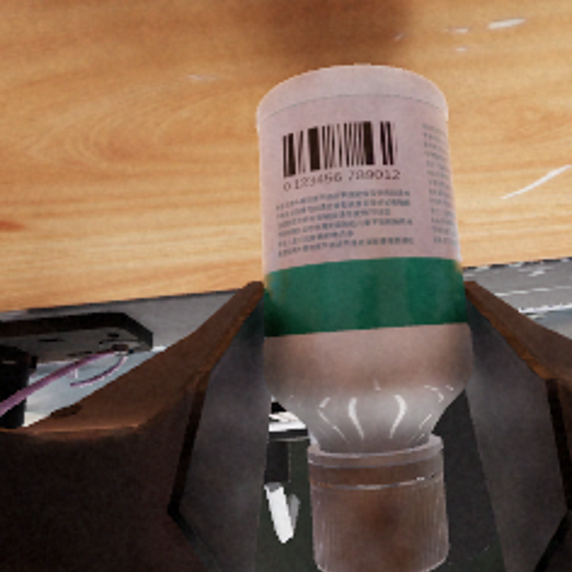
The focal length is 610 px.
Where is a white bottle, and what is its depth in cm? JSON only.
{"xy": [347, 362], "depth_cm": 11.2}
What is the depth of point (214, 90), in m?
0.167
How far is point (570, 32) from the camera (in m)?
0.160
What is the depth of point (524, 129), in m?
0.206
